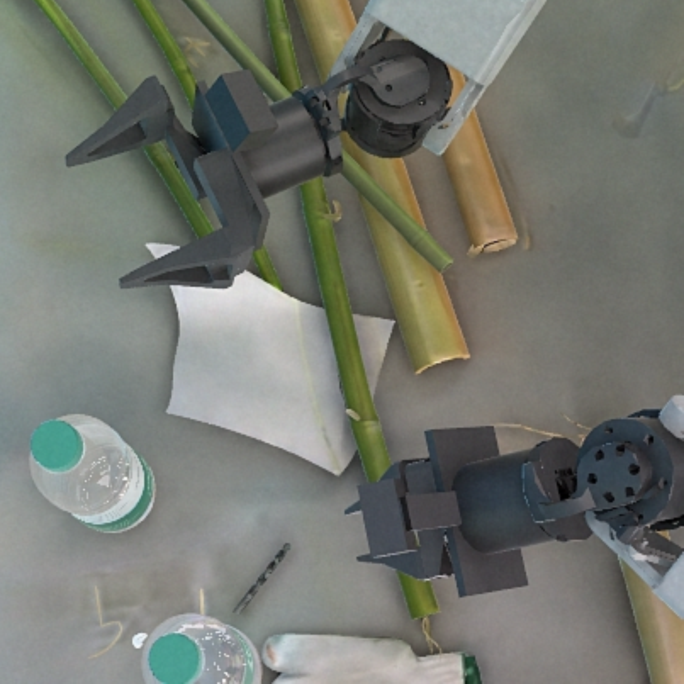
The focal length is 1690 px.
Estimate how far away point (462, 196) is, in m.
1.24
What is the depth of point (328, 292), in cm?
122.3
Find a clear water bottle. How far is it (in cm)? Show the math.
Position in the image: (97, 496)
Opposite edges: (67, 510), (122, 441)
Apparent size = sqrt((122 - 67)^2 + (510 - 441)^2) = 88 px
Real size: about 5.7 cm
Distance = focal length * real size / apparent size = 1690 * 5.7 / 88 = 109.5 cm
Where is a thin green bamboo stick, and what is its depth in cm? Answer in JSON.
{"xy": [197, 0], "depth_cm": 128.5}
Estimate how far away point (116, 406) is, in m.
1.25
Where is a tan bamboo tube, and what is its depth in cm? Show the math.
Position in the image: (469, 160)
Opposite edges: (453, 190), (497, 175)
Apparent size = sqrt((497 - 453)^2 + (190 - 175)^2) = 46 px
Real size: about 3.3 cm
Distance = focal length * real size / apparent size = 1690 * 3.3 / 46 = 121.2 cm
